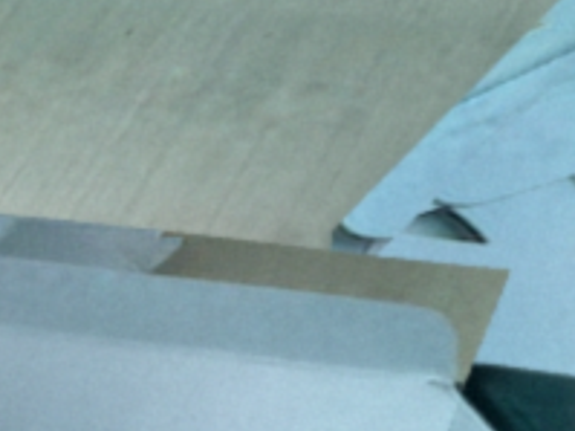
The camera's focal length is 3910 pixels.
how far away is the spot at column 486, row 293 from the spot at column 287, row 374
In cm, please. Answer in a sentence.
I'd say 4.3 centimetres.
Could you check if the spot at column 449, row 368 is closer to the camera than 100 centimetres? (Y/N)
Y
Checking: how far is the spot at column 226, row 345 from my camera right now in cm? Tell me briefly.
75.5 centimetres or so.
